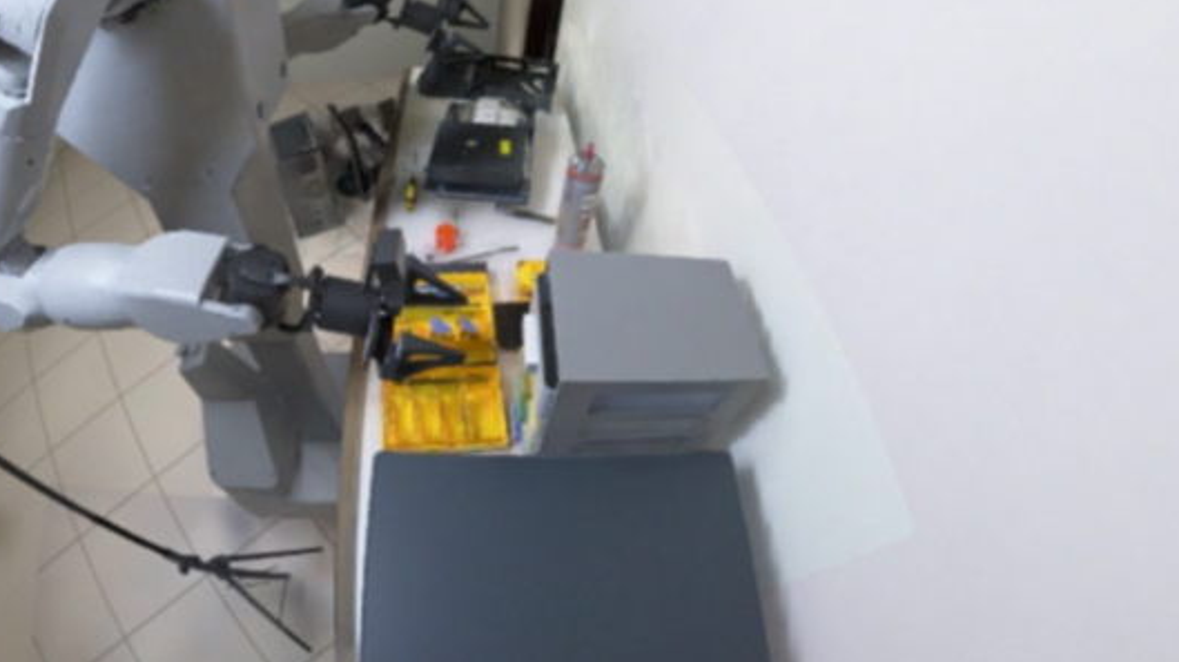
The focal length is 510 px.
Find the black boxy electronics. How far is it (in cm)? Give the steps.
Pixel: (466, 161)
Edge pixels: (432, 150), (527, 159)
Span in the image = √((527 − 432)² + (159 − 150)²) = 95 px
Real span ≈ 16.1 cm
Distance from the camera = focal length × real span ÷ span in the image = 510 × 16.1 ÷ 95 = 86.4 cm
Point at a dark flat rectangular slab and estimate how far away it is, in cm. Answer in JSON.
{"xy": [576, 587], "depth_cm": 38.1}
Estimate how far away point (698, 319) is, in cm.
44.6
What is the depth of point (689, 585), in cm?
38.9
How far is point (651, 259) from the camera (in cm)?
48.4
